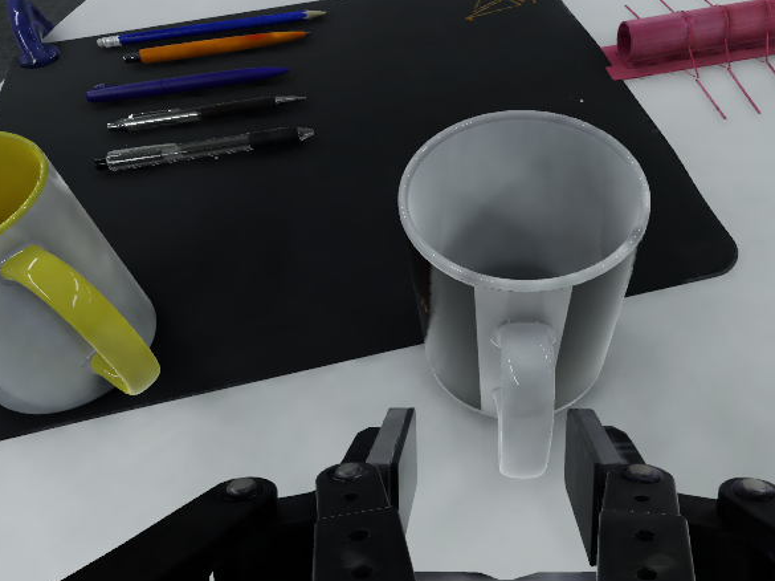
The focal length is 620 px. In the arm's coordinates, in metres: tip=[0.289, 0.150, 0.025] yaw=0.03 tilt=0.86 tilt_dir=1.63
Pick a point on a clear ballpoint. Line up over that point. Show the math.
Clear ballpoint: pixel (289, 138)
Going straight down, the gripper lands at: (496, 557)
Offset right in the picture: about -0.126 m
Offset up in the picture: about 0.261 m
Picture right, in the arm's axes = (cos(yaw), sin(yaw)) = (cos(0.03), sin(0.03)) = (1.000, 0.030)
Picture up, in the arm's axes = (-sin(yaw), cos(yaw)) = (-0.030, 1.000)
Move = offset right * picture right + offset up * picture up = -0.126 * (1.000, 0.030) + 0.261 * (-0.030, 1.000) = (-0.134, 0.257) m
New position = tip + move = (0.289, 0.150) + (-0.134, 0.257) = (0.155, 0.407) m
Length of the move = sqrt((-0.134)^2 + 0.257^2) = 0.290 m
Already lined up (within 0.02 m)? 0.290 >= 0.02, so no
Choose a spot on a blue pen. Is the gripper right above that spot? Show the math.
Blue pen: pixel (212, 78)
Going straight down, the gripper lands at: (496, 557)
Offset right in the picture: about -0.193 m
Offset up in the picture: about 0.330 m
Picture right, in the arm's axes = (cos(yaw), sin(yaw)) = (cos(0.03), sin(0.03)) = (1.000, 0.030)
Picture up, in the arm's axes = (-sin(yaw), cos(yaw)) = (-0.030, 1.000)
Move = offset right * picture right + offset up * picture up = -0.193 * (1.000, 0.030) + 0.330 * (-0.030, 1.000) = (-0.203, 0.324) m
New position = tip + move = (0.289, 0.150) + (-0.203, 0.324) = (0.086, 0.474) m
Length of the move = sqrt((-0.203)^2 + 0.324^2) = 0.382 m
Lined up (within 0.02 m)? 0.382 >= 0.02, so no
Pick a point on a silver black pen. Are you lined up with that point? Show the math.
Silver black pen: pixel (174, 116)
Going straight down, the gripper lands at: (496, 557)
Offset right in the picture: about -0.209 m
Offset up in the picture: about 0.289 m
Picture right, in the arm's axes = (cos(yaw), sin(yaw)) = (cos(0.03), sin(0.03)) = (1.000, 0.030)
Picture up, in the arm's axes = (-sin(yaw), cos(yaw)) = (-0.030, 1.000)
Move = offset right * picture right + offset up * picture up = -0.209 * (1.000, 0.030) + 0.289 * (-0.030, 1.000) = (-0.218, 0.283) m
New position = tip + move = (0.289, 0.150) + (-0.218, 0.283) = (0.071, 0.433) m
Length of the move = sqrt((-0.218)^2 + 0.283^2) = 0.357 m
Lined up (within 0.02 m)? 0.357 >= 0.02, so no
